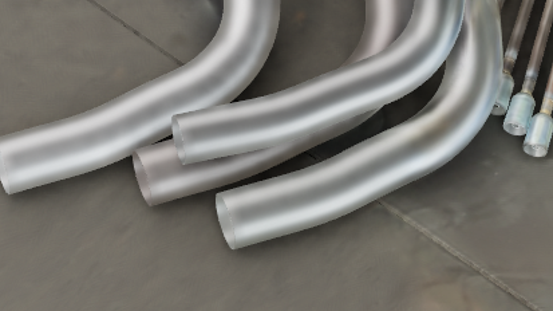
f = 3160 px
| the bent metal pipe at column 39, row 154 depth from viewpoint (metres) | 3.36 |
| point column 431, row 10 camera depth (metres) | 3.38 |
| viewer distance to the metal tube at column 538, row 129 (metres) | 3.45 |
